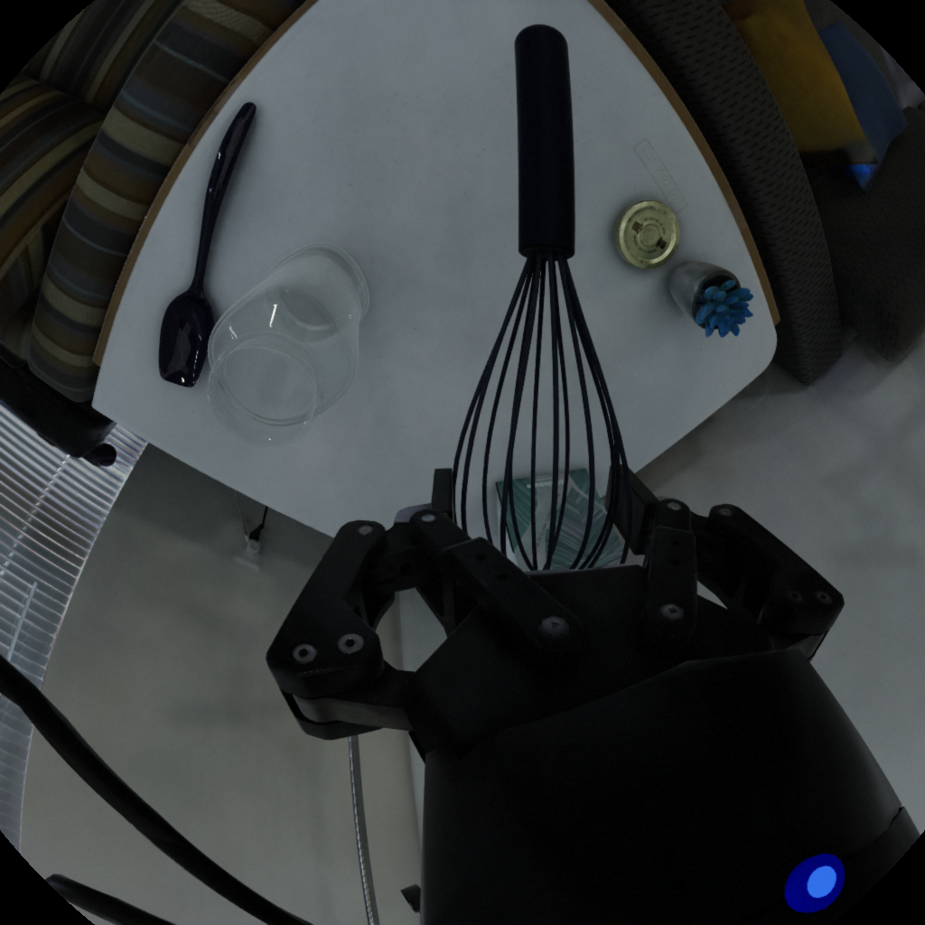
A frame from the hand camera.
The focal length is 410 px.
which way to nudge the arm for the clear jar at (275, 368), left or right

left

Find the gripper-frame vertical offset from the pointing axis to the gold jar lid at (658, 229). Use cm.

Shift 15.0 cm up.

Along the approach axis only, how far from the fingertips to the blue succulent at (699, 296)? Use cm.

Close to 16.8 cm.

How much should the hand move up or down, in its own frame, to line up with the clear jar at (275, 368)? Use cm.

Move 3.3 cm up.

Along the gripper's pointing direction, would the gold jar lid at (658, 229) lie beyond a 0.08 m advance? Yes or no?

Yes.

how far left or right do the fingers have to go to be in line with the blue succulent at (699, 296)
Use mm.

Estimate: 181 mm right.

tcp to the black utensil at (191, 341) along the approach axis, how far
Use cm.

Approx. 17.2 cm.

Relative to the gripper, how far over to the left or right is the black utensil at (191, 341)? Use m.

My estimate is 0.273 m left.

